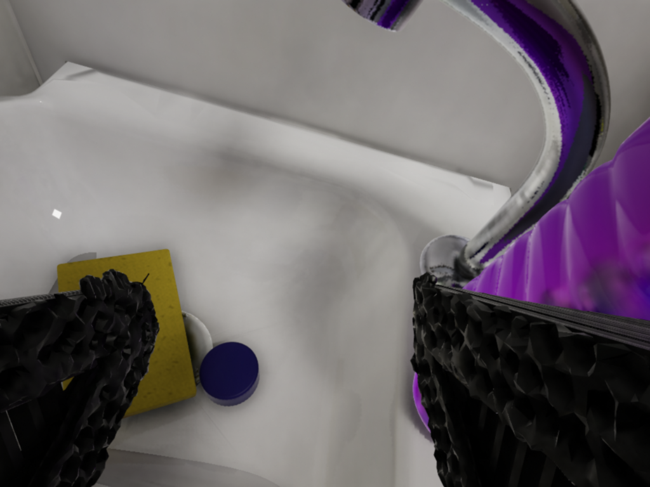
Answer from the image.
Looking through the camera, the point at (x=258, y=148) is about 10.9 in away.
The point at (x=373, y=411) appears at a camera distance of 8.6 in.
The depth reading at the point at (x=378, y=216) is 10.8 in.
